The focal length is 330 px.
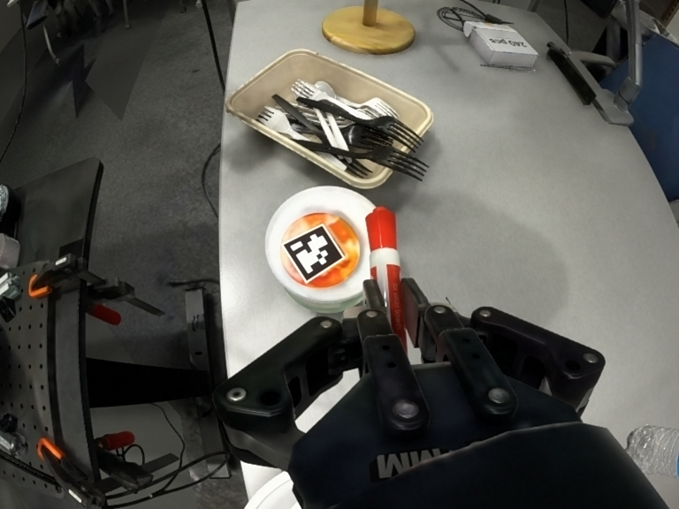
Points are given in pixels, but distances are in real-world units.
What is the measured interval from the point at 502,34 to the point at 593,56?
58.4cm

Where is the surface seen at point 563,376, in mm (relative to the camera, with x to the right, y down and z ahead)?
(71, 39, 81)

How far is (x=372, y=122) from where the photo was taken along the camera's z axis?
1.109 feet

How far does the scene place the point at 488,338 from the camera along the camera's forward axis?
0.394ft

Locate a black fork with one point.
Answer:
[378,155]

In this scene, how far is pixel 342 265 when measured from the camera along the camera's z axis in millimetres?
250

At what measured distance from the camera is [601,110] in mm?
451

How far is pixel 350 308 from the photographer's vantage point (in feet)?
0.472

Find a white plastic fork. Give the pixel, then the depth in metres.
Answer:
(372,104), 0.364 metres

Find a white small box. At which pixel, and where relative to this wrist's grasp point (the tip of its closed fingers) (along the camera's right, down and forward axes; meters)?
(504, 50), offset (0.261, -0.377, 0.266)

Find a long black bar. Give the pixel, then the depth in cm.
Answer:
[577,82], 46.9 cm

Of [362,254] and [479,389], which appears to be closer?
[479,389]

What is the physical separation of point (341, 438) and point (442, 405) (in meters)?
0.029

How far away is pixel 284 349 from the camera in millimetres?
105

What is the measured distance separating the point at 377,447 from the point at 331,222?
0.208 metres

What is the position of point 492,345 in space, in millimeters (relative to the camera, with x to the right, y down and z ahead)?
(67, 40, 129)

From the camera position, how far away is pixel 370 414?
0.078m

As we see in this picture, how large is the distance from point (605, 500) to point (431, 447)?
46mm

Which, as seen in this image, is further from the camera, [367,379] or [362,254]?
[362,254]

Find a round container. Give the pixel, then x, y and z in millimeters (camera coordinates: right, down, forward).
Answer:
[324, 253], at (-12, -1, 252)

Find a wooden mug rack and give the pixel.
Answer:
(363, 28)

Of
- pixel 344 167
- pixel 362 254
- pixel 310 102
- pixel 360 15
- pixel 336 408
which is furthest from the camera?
pixel 360 15

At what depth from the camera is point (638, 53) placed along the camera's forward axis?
35.9cm
